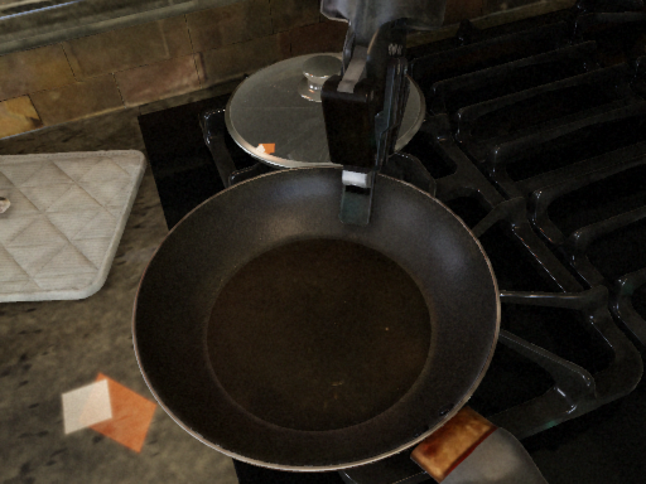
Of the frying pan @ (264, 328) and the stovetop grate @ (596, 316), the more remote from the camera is the stovetop grate.
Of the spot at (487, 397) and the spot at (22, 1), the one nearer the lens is the spot at (487, 397).
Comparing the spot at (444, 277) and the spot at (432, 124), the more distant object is the spot at (432, 124).
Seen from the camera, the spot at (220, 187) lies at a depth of 0.582 metres.
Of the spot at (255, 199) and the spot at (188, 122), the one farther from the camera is the spot at (188, 122).
